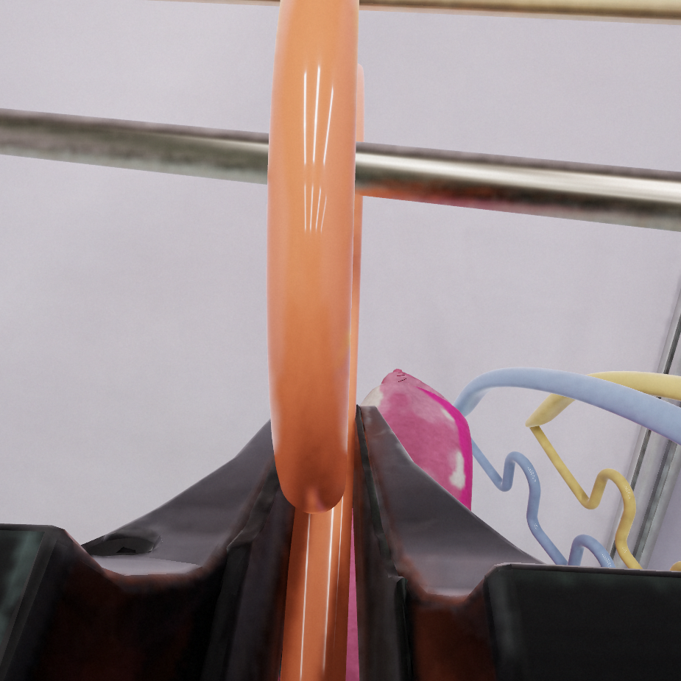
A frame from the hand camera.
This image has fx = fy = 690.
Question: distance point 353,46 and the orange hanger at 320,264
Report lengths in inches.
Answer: 0.7 in.

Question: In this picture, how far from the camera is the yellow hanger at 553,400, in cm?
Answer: 31.5 cm.

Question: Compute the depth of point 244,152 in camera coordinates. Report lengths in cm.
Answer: 12.7 cm.

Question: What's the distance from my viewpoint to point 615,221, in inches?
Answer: 4.5 in.

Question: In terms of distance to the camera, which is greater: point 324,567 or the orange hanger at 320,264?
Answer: Point 324,567.

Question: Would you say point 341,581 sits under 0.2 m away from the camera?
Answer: Yes.

